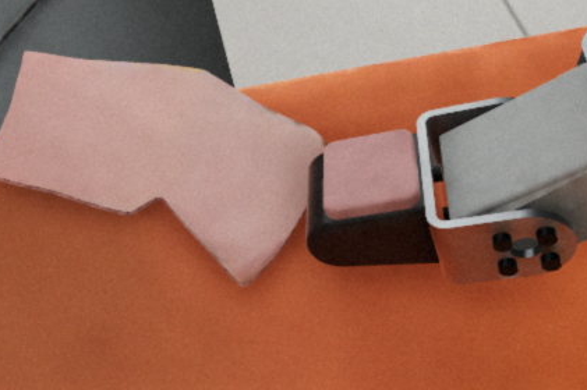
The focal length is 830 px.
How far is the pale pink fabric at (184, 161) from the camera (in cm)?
22.5
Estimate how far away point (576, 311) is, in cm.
19.8
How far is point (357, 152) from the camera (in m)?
0.187
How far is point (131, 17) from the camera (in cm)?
74.2
